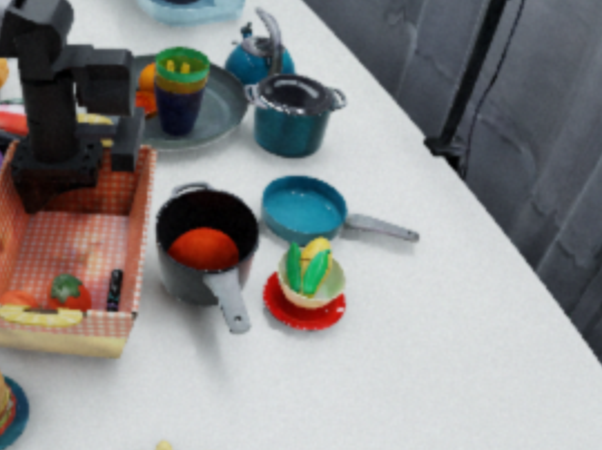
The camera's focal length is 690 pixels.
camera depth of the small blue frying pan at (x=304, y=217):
91.7 cm
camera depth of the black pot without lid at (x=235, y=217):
80.2 cm
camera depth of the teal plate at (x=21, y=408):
62.4 cm
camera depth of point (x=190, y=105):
95.1 cm
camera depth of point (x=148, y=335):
73.3 cm
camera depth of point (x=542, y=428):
73.5 cm
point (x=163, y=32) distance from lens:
123.9 cm
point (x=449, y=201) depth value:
100.6 cm
